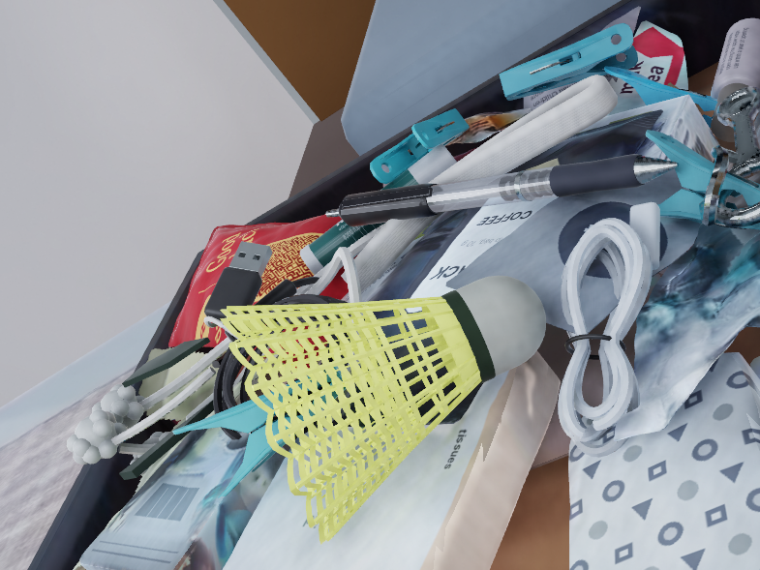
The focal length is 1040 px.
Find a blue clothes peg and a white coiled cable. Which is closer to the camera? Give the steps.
Blue clothes peg: pixel (532, 74), depth ≈ 42.5 cm
White coiled cable: pixel (622, 395), depth ≈ 25.7 cm
Compare the depths: 25.7 < 42.5
Closer to the camera: white coiled cable
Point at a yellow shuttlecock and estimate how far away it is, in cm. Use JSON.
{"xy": [505, 315], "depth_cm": 27.2}
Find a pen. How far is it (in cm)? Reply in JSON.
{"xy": [515, 186], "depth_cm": 33.5}
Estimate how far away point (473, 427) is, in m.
0.283
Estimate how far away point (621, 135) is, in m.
0.364
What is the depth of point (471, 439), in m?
0.280
